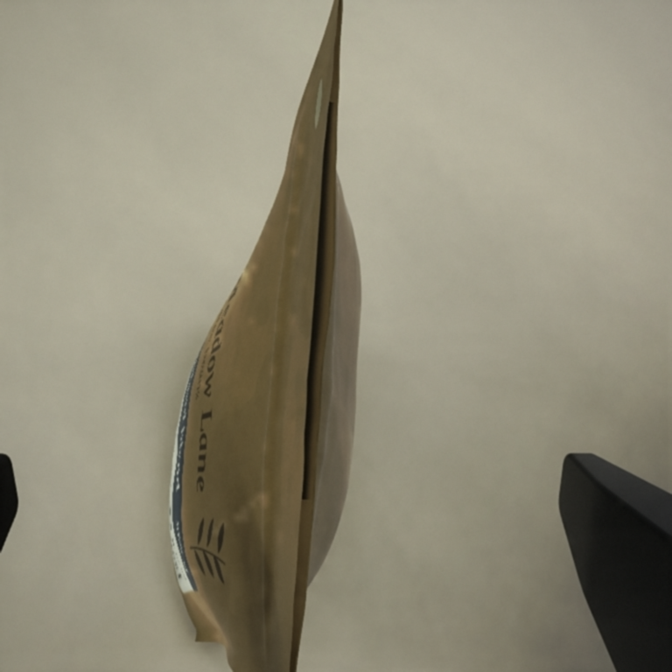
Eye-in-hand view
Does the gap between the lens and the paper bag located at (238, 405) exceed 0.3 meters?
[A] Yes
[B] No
[B] No
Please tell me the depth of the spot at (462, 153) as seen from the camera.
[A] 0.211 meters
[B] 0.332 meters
[B] 0.332 meters
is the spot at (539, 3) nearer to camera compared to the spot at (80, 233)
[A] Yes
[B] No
[B] No
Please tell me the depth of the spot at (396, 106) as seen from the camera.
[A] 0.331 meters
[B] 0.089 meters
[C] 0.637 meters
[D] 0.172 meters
[A] 0.331 meters
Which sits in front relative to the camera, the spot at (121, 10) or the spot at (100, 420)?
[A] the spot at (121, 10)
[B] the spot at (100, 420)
[B] the spot at (100, 420)
